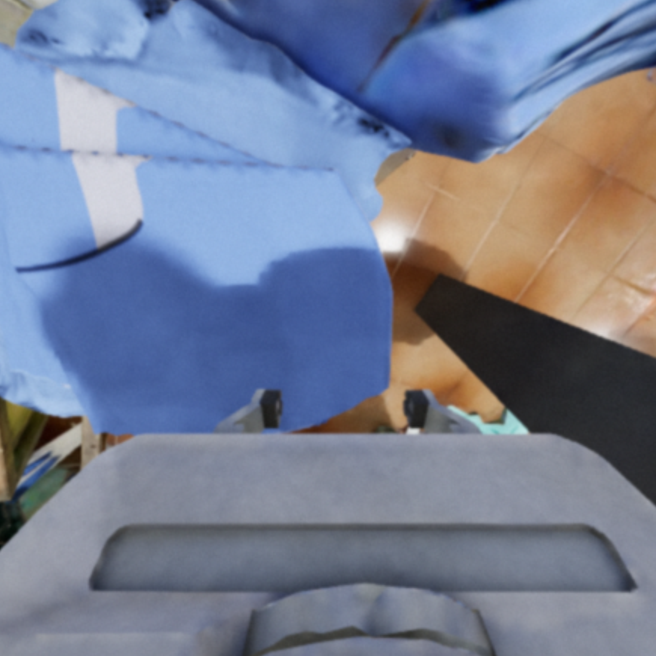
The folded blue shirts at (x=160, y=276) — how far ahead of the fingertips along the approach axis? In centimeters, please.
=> roughly 11.7cm
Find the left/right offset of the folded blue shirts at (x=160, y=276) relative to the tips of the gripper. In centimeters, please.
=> 17.3cm to the left
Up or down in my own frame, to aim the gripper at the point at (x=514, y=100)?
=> up
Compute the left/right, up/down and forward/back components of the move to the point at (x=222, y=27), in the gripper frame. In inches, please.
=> 3.9in to the left, 9.9in up, 6.7in forward
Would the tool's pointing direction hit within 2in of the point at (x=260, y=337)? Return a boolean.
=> false
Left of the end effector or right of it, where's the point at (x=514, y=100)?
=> right
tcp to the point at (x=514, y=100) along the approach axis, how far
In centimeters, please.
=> roughly 6.6cm
